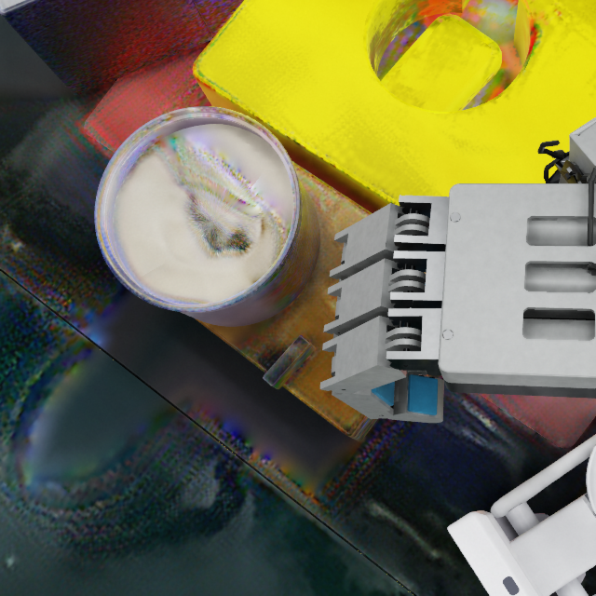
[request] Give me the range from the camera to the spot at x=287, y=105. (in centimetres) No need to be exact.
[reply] 80 cm
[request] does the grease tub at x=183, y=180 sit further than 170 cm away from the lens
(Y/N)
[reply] N
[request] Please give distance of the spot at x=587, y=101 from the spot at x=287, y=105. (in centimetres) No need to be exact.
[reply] 20 cm
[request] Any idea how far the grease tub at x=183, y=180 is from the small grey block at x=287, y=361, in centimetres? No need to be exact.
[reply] 14 cm
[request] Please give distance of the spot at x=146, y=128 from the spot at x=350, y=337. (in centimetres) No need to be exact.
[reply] 21 cm
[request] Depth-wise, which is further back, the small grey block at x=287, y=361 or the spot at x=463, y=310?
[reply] The small grey block at x=287, y=361
